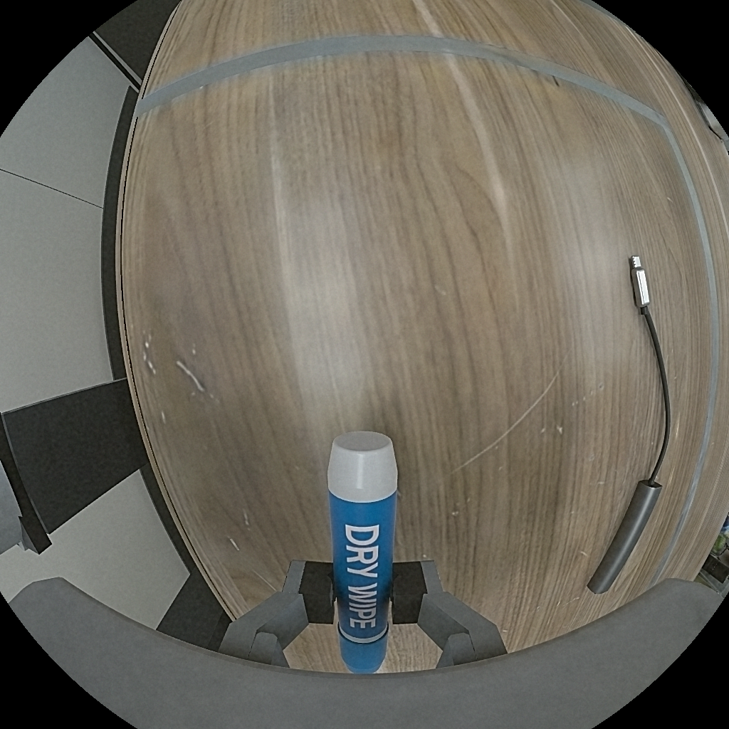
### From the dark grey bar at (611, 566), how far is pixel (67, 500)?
about 558 mm

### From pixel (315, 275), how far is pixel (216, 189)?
about 72 mm

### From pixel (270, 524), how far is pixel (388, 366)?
about 107 mm

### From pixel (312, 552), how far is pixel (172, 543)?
about 1418 mm

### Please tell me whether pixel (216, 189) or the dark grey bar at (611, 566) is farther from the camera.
the dark grey bar at (611, 566)

